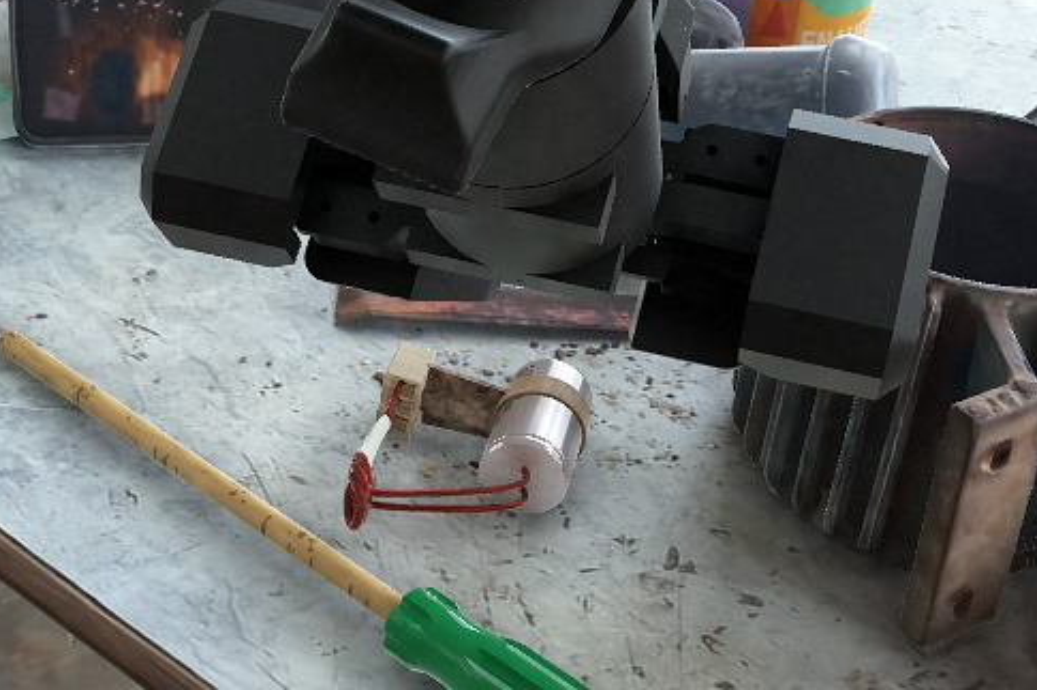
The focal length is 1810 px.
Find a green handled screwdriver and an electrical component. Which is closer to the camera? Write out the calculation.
Green handled screwdriver: at (454, 663), depth ≈ 49.6 cm
Electrical component: at (537, 413), depth ≈ 57.8 cm
Compare the depths: 49.6 < 57.8
Closer: green handled screwdriver
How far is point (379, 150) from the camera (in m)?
0.305
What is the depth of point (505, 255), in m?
0.397
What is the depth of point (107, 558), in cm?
53.9
